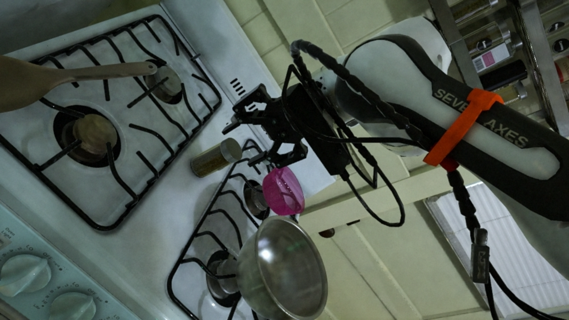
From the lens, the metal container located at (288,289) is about 25 inches away.
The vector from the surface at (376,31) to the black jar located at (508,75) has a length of 11 inches.
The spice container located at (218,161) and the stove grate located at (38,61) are 11 inches apart.
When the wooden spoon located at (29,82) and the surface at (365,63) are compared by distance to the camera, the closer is the surface at (365,63).
